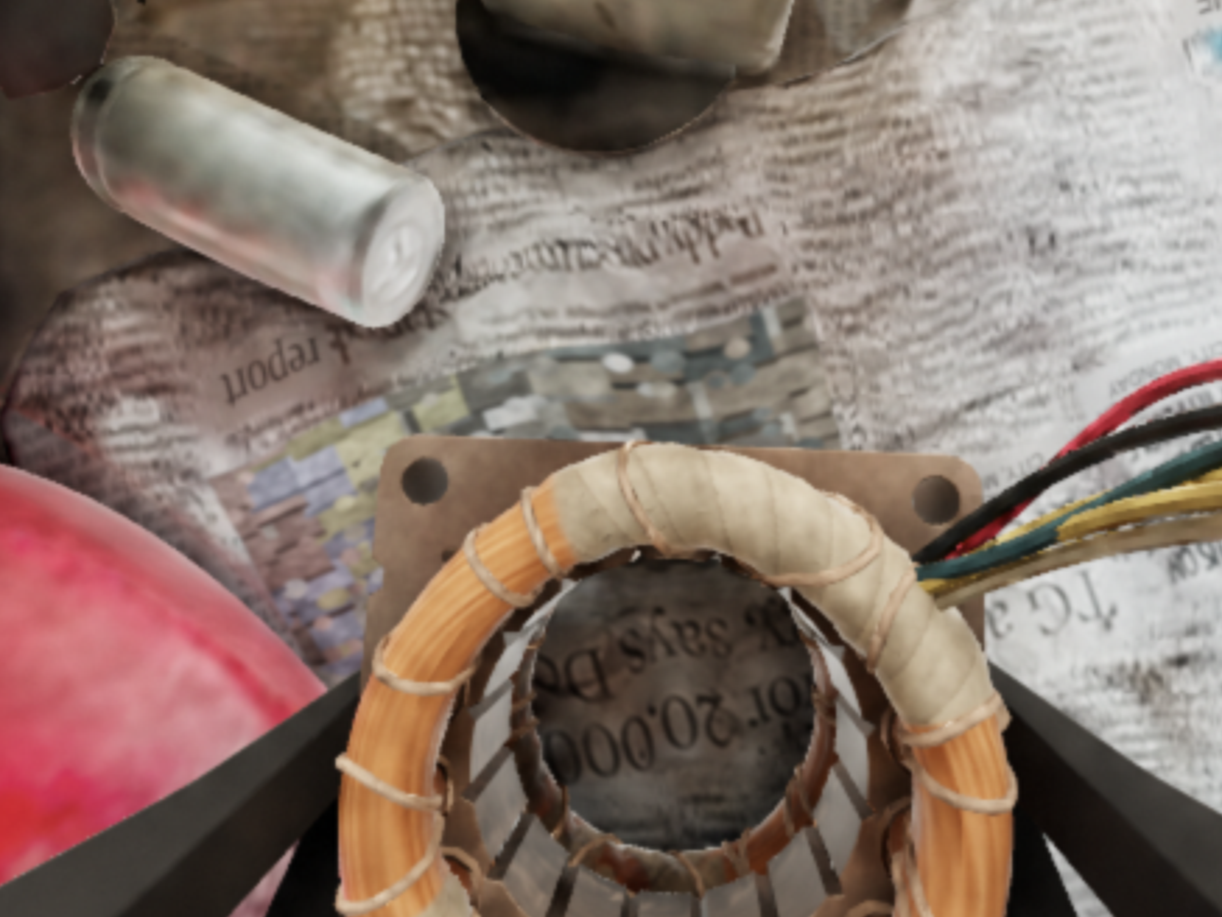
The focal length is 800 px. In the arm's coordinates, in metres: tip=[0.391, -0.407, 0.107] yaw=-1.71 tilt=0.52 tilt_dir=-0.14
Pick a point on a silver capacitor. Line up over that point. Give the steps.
Silver capacitor: pixel (367, 272)
Where the gripper would land: (675, 645)
Offset right in the picture ≈ -0.048 m
Offset up in the picture ≈ 0.060 m
Picture right, in the arm's axes = (cos(yaw), sin(yaw)) = (cos(-1.71), sin(-1.71)) = (-0.139, -0.990)
Picture up, in the arm's axes = (-sin(yaw), cos(yaw)) = (0.990, -0.139)
Move = offset right × picture right + offset up × picture up = -0.048 × (-0.139, -0.990) + 0.060 × (0.990, -0.139) = (0.066, 0.039) m
New position = tip + move = (0.391, -0.407) + (0.066, 0.039) = (0.457, -0.368) m
Length of the move = √(0.066² + 0.039²) = 0.077 m
Already lined up (within 0.02 m)? 0.077 ≥ 0.02, so no
